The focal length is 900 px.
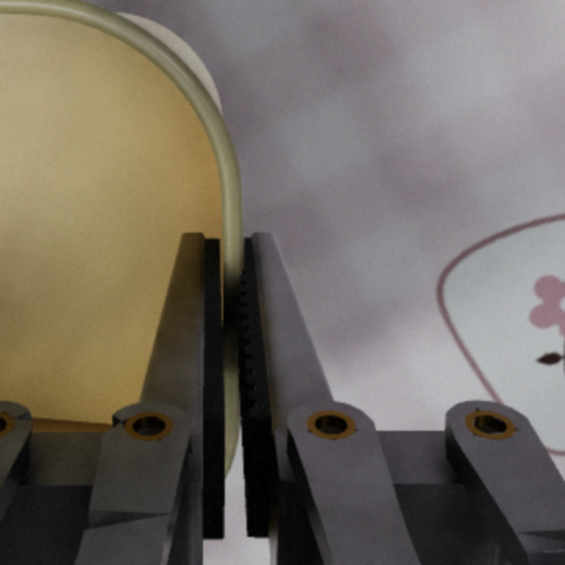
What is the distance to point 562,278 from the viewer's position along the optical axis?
25.9 cm

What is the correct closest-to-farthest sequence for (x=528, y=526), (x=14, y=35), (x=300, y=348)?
(x=528, y=526) → (x=300, y=348) → (x=14, y=35)

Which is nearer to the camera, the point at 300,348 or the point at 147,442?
the point at 147,442

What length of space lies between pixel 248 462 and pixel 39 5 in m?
0.083

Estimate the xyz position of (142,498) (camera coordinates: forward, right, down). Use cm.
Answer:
(9.9, -1.5, 2.3)

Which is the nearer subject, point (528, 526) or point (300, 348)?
point (528, 526)

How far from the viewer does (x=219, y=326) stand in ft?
0.475

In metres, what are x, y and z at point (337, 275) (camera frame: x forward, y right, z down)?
(0.264, 0.016, -0.002)

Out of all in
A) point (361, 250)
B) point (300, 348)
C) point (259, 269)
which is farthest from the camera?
point (361, 250)

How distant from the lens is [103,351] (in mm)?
219

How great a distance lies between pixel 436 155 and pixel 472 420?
14.3 cm

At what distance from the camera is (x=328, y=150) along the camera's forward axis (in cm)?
24.9

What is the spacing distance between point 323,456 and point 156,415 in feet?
0.070

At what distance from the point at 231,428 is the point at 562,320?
0.415 ft

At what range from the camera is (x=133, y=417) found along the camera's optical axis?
11.2 centimetres

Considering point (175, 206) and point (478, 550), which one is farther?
point (175, 206)

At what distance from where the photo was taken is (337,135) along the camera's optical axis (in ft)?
0.809

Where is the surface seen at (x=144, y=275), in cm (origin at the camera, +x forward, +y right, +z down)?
(20.9, -3.2, -0.2)

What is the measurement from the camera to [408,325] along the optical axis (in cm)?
26.9

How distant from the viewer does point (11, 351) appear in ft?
0.728

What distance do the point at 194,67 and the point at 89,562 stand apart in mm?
114

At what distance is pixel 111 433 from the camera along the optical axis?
0.109m

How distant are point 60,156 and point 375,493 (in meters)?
0.126
